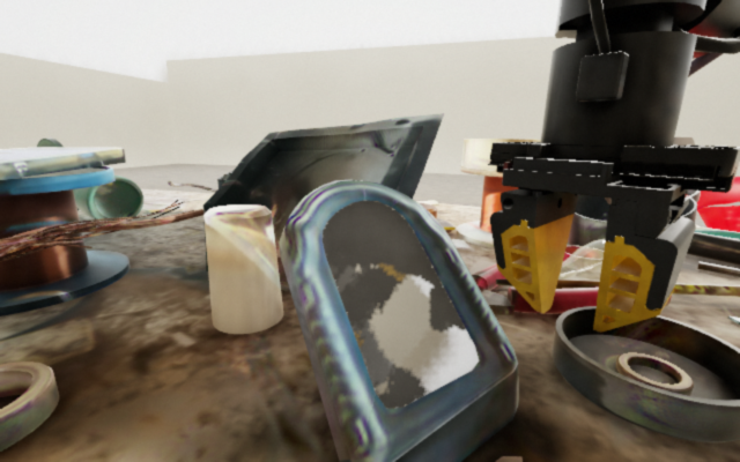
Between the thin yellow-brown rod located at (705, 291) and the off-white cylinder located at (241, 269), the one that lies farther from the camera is the thin yellow-brown rod.
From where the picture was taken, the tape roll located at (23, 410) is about 13.7 cm away.
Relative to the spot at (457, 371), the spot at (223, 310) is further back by 6.5 cm.
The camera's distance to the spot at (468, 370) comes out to 14.7 cm.
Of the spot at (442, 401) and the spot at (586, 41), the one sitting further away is the spot at (586, 41).
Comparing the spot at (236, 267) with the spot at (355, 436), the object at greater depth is the spot at (236, 267).
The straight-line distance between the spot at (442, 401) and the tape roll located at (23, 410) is 16.2 cm.
